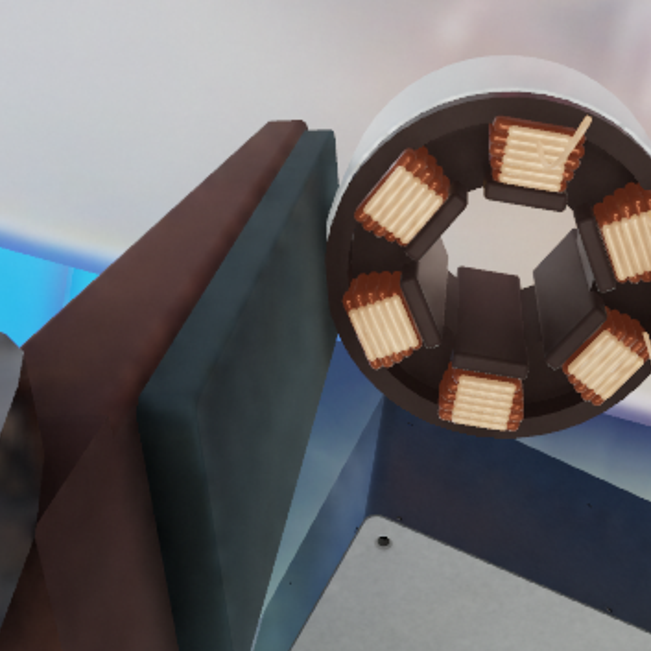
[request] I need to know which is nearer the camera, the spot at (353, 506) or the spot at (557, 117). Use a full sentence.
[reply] Between the spot at (353, 506) and the spot at (557, 117), the lens is nearest to the spot at (557, 117).
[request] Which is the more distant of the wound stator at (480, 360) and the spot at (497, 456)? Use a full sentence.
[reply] Of the wound stator at (480, 360) and the spot at (497, 456), the one with the larger depth is the spot at (497, 456).
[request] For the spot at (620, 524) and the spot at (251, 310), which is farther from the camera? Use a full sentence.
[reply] Of the two, the spot at (620, 524) and the spot at (251, 310), the farther is the spot at (620, 524).
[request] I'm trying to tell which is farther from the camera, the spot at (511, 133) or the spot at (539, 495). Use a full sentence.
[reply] Between the spot at (511, 133) and the spot at (539, 495), the object deeper in the scene is the spot at (539, 495).
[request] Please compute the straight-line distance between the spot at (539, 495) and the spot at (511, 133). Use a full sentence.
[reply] The direct distance between the spot at (539, 495) and the spot at (511, 133) works out to 76.3 centimetres.
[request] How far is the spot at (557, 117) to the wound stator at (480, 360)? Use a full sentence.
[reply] The vector from the spot at (557, 117) to the wound stator at (480, 360) has a length of 2.4 centimetres.
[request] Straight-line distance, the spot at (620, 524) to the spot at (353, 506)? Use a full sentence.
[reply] distance from the spot at (620, 524) to the spot at (353, 506) is roughly 23.8 centimetres
